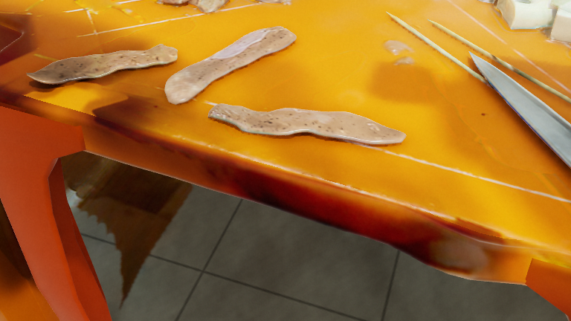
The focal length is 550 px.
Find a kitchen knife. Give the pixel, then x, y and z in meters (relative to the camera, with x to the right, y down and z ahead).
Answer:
[549,121], at (0.186, -0.027, 0.390)

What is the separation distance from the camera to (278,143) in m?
0.38

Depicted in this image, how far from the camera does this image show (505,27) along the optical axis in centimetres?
49.6

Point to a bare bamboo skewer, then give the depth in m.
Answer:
[444,28], 0.485 m

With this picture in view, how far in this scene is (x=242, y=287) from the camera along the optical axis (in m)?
1.14

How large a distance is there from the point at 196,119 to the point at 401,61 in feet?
0.58

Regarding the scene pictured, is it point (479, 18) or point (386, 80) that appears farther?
point (479, 18)

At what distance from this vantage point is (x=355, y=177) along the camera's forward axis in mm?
355

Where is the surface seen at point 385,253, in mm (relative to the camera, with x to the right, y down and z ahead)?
(218, 203, 1209)

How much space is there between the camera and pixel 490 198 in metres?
0.34

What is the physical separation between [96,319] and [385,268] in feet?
2.09

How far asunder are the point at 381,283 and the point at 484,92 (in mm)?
793

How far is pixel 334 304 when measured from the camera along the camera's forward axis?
111.6cm

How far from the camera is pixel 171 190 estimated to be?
133.4 cm

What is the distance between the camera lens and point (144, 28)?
19.04 inches

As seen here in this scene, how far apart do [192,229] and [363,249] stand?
384mm

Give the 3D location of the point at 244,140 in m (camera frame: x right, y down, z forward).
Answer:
(-0.028, -0.013, 0.379)

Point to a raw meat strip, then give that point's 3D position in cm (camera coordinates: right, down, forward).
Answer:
[259, 122], at (-1.8, -2.7, 38.5)

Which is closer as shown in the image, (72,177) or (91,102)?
(91,102)

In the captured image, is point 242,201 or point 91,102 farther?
point 242,201
